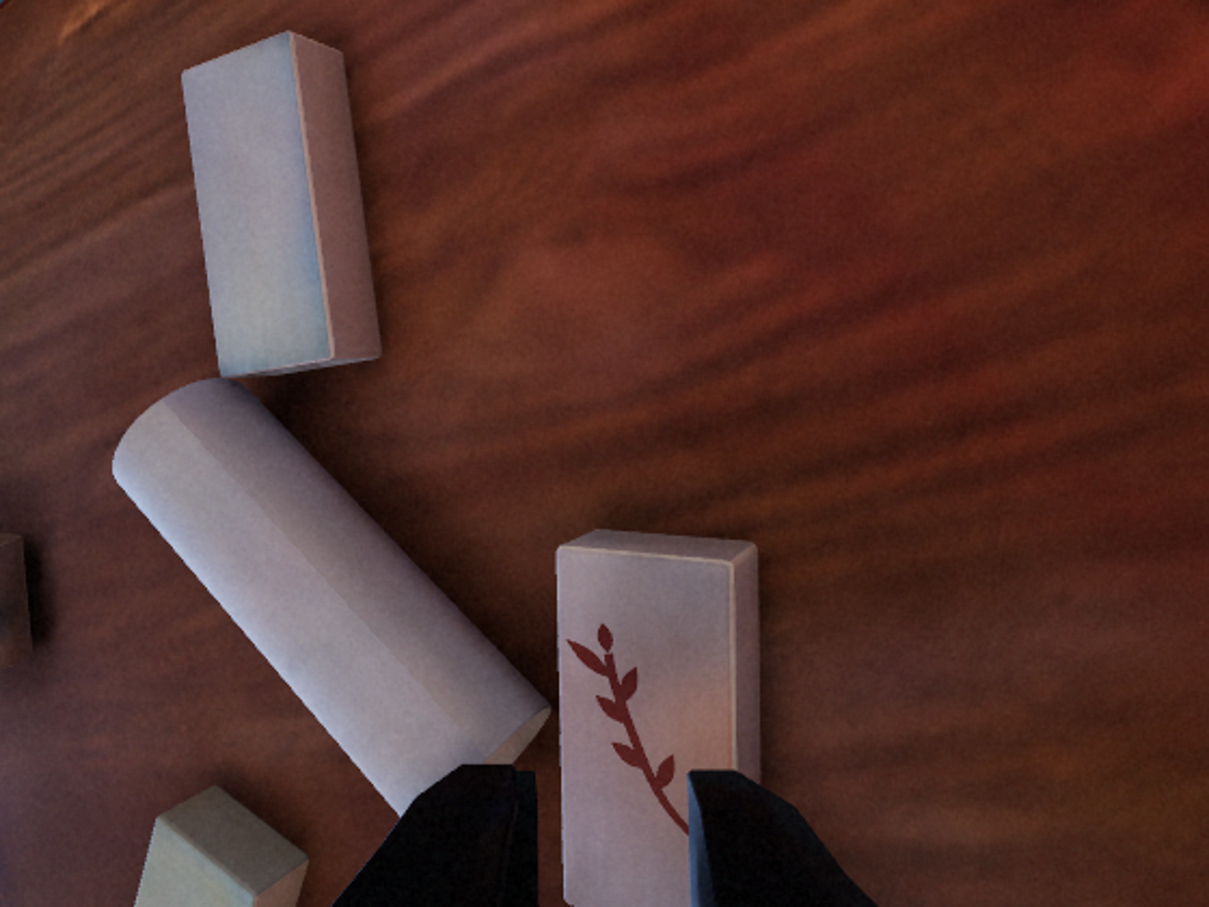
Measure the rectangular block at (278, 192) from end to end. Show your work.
Real size ≈ 6.2 cm
Edge pixels: (259, 41), (302, 371)
Size in pixels = √((302 − 259)² + (371 − 41)²) = 333 px
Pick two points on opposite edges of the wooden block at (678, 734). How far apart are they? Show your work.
Real size ≈ 3.2 cm
Edge pixels: (561, 734), (759, 734)
Size in pixels = 759 − 561 = 198 px
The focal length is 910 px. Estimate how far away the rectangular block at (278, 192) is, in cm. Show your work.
Distance from the camera = focal length × real size ÷ size in pixels = 910 × 6.2 ÷ 333 = 16.9 cm
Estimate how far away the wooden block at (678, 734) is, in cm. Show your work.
Distance from the camera = focal length × real size ÷ size in pixels = 910 × 3.2 ÷ 198 = 14.7 cm
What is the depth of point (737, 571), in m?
0.137
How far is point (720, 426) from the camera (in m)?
0.150
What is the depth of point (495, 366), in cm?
16.8
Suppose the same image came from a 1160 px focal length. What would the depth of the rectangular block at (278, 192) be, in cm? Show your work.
Distance from the camera = focal length × real size ÷ size in pixels = 1160 × 6.2 ÷ 333 = 21.6 cm
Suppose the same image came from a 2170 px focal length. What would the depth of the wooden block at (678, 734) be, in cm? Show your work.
Distance from the camera = focal length × real size ÷ size in pixels = 2170 × 3.2 ÷ 198 = 35.1 cm
